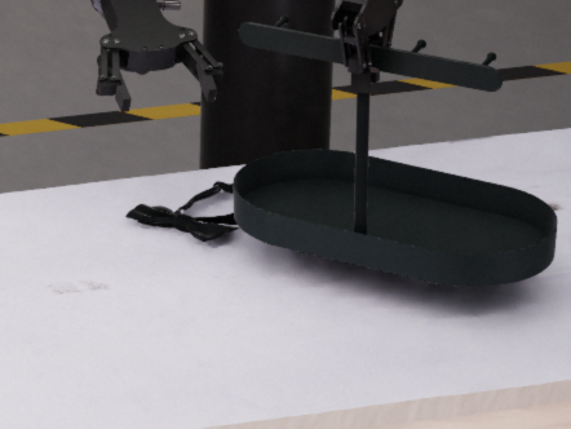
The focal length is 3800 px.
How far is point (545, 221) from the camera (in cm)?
334.1
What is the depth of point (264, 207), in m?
3.40
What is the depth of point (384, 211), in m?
3.39
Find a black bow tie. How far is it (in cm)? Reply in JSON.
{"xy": [194, 226], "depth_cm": 343.5}
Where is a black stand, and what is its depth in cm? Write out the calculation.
Pixel: (296, 208)
Edges: (267, 156), (556, 224)
Size in pixels = √((556 - 267)² + (224 - 156)²) = 297 px
Physical size ≈ 27.6 cm
Distance from the camera = focal length · physical size / size in pixels = 3800 · 27.6 / 297 = 353.1 cm
